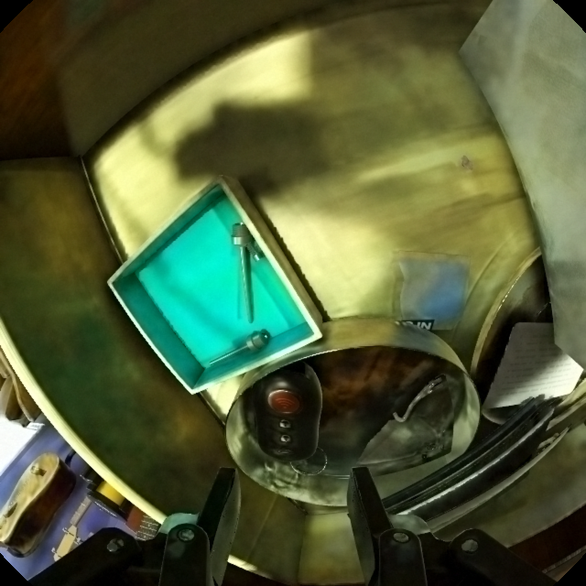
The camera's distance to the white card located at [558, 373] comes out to 10 cm.
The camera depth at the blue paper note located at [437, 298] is 10 cm.
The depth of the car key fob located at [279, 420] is 11 cm.
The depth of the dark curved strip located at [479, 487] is 10 cm.
